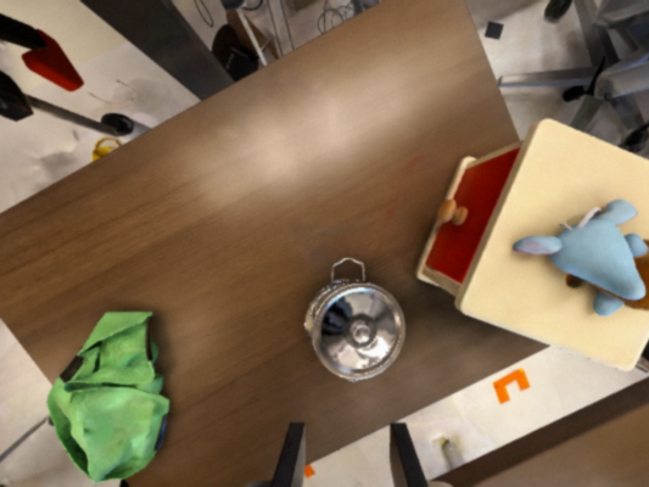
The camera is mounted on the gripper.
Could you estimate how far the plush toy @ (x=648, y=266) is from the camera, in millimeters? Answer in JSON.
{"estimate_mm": 128}

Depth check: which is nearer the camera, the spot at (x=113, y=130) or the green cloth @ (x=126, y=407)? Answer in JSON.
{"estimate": "green cloth @ (x=126, y=407)"}

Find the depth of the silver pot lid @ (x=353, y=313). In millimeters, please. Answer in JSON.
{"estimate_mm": 244}

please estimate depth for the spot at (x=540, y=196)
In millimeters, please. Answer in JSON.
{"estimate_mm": 157}

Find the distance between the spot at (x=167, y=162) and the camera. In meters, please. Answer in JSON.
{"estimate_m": 0.280}

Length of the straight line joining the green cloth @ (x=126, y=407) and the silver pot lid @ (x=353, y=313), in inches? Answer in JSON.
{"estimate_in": 11.1}

